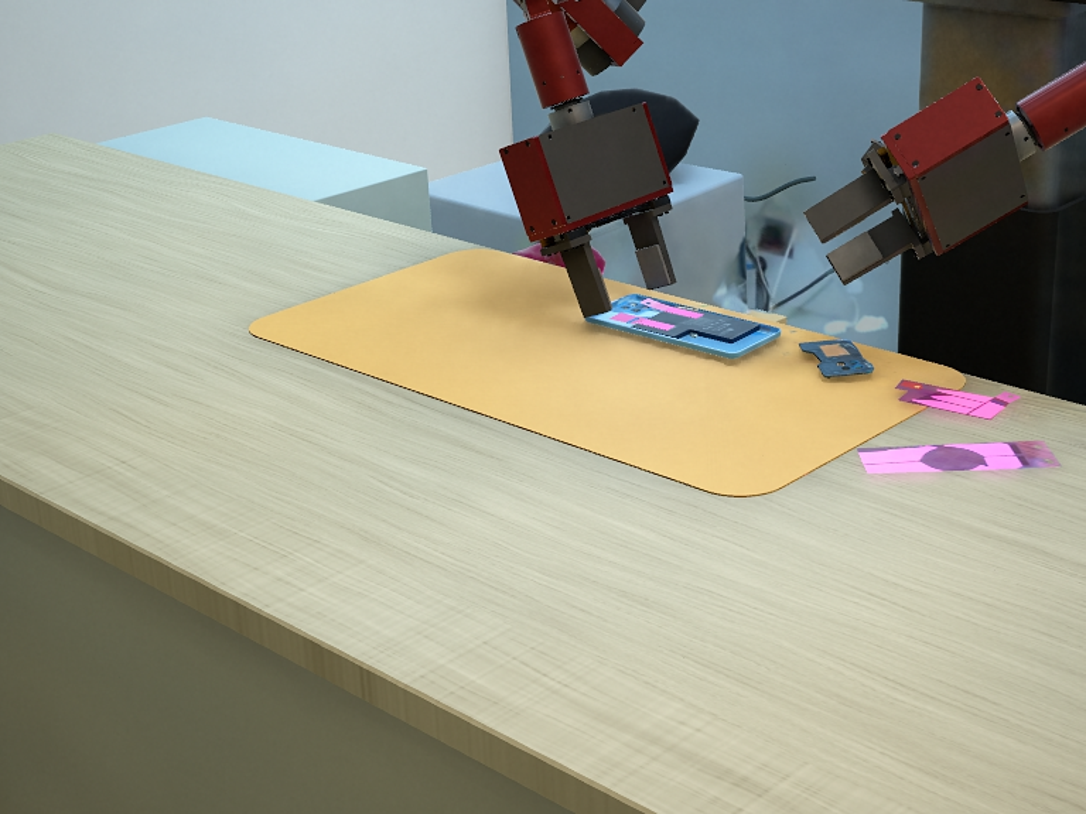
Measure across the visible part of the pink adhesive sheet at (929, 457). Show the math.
Real span ≈ 13.5 cm
Edges: (861, 459), (1053, 454)
Span in pixels = √((1053 − 861)² + (459 − 454)²) = 192 px
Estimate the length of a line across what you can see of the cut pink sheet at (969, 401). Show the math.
Real span ≈ 7.7 cm
Edges: (903, 394), (1006, 406)
Span in pixels = √((1006 − 903)² + (406 − 394)²) = 104 px
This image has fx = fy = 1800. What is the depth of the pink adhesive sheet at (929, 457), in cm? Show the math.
Distance = focal length × real span ÷ span in pixels = 1800 × 13.5 ÷ 192 = 126.6 cm
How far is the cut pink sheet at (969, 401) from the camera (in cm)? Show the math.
Distance = focal length × real span ÷ span in pixels = 1800 × 7.7 ÷ 104 = 133.3 cm
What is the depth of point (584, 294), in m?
1.530
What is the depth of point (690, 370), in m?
1.454
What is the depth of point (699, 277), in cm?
265.5
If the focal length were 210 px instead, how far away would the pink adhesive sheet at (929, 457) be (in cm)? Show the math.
Distance = focal length × real span ÷ span in pixels = 210 × 13.5 ÷ 192 = 14.8 cm
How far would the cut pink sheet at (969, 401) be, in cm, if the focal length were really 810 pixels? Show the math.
Distance = focal length × real span ÷ span in pixels = 810 × 7.7 ÷ 104 = 60.0 cm
